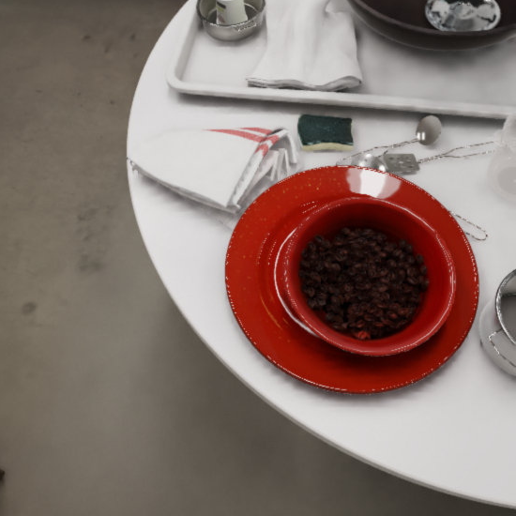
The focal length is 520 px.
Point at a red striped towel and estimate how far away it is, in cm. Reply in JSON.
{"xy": [218, 169], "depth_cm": 60.2}
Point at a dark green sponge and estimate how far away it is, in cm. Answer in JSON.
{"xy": [328, 134], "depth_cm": 64.1}
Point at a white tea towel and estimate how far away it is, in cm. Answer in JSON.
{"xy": [296, 22], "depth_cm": 67.7}
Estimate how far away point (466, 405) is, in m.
0.488
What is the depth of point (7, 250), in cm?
150.0
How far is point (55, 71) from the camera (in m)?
1.843
